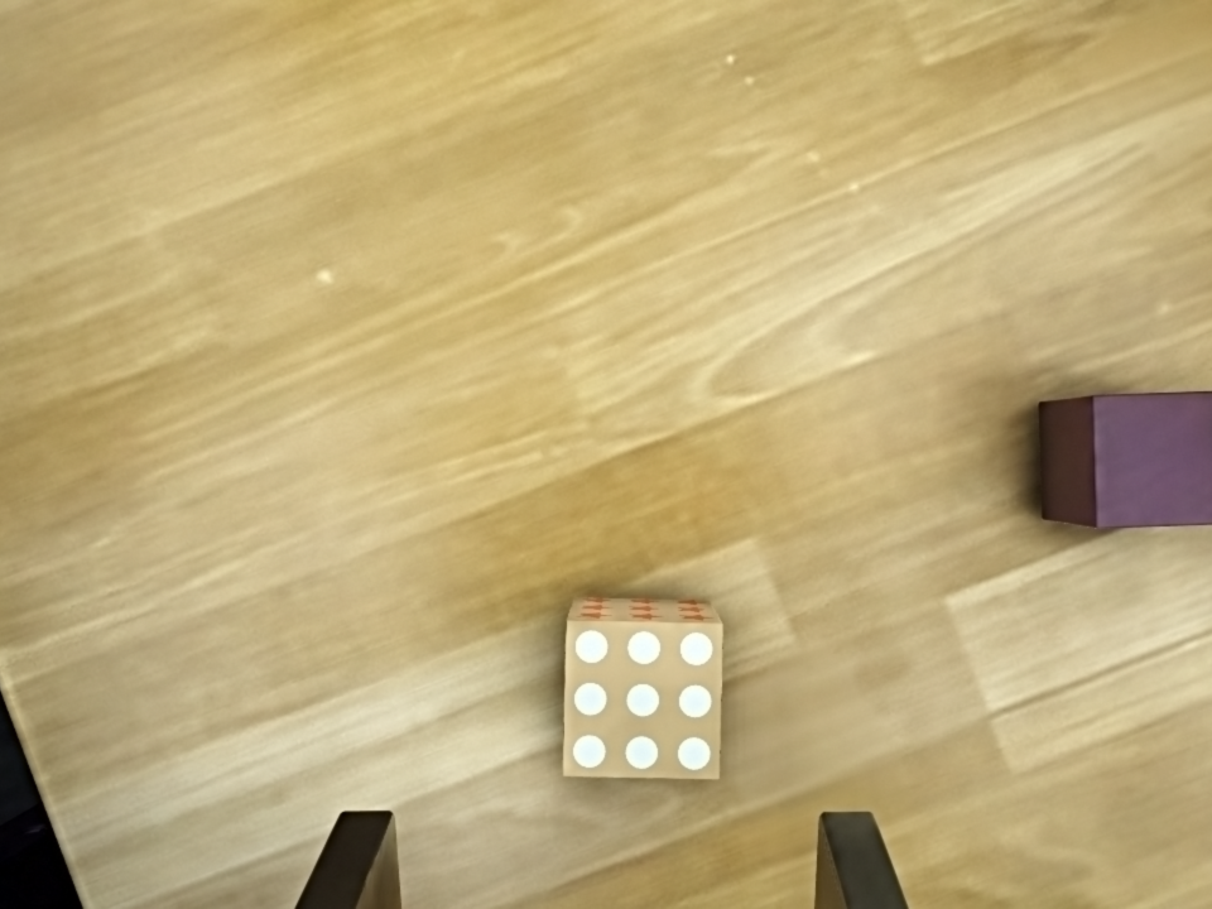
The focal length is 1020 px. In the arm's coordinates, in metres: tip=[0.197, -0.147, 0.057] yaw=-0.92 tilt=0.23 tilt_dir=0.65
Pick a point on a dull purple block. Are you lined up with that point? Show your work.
Dull purple block: pixel (1136, 463)
Where the gripper would land: (612, 767)
Error right in the picture ≈ 0.099 m
Error up in the picture ≈ 0.056 m
Picture right, in the arm's axes = (cos(yaw), sin(yaw)) = (cos(-0.92), sin(-0.92)) = (0.606, -0.796)
Picture up, in the arm's axes = (-sin(yaw), cos(yaw)) = (0.796, 0.606)
Move = error right × picture right + error up × picture up = 0.099 × (0.606, -0.796) + 0.056 × (0.796, 0.606) = (0.105, -0.045) m
Target = tip + move = (0.197, -0.147) + (0.105, -0.045) = (0.302, -0.192) m
Length of the move = √(0.105² + (-0.045)²) = 0.114 m
Lined up (within 0.02 m)? 0.114 ≥ 0.02, so no
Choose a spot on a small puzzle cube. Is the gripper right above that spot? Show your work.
Small puzzle cube: pixel (647, 697)
Where the gripper would land: (612, 767)
Error right in the picture ≈ 0.007 m
Error up in the picture ≈ 0.012 m
Picture right, in the arm's axes = (cos(yaw), sin(yaw)) = (cos(-0.92), sin(-0.92)) = (0.606, -0.796)
Picture up, in the arm's axes = (-sin(yaw), cos(yaw)) = (0.796, 0.606)
Move = error right × picture right + error up × picture up = 0.007 × (0.606, -0.796) + 0.012 × (0.796, 0.606) = (0.014, 0.002) m
Target = tip + move = (0.197, -0.147) + (0.014, 0.002) = (0.211, -0.145) m
Length of the move = √(0.014² + 0.002²) = 0.014 m
Lined up (within 0.02 m)? 0.014 < 0.02, so yes
